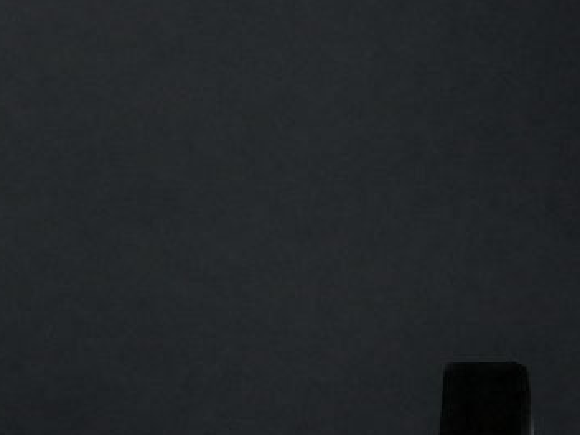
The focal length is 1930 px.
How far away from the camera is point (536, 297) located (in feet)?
0.738

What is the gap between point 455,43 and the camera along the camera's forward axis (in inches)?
8.51

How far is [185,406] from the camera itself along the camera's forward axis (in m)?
0.235

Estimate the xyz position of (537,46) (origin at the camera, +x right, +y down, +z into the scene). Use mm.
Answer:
(28, -19, 215)

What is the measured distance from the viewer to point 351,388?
23.2 cm

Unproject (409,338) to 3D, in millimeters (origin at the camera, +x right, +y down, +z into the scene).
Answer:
(14, 14, 229)

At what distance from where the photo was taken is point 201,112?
0.729ft

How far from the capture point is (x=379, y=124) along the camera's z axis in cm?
22.0

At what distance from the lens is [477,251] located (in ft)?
0.735

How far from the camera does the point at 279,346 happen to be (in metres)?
0.231

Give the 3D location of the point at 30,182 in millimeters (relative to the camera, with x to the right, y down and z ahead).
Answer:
(-30, -4, 228)

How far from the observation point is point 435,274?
0.226 m
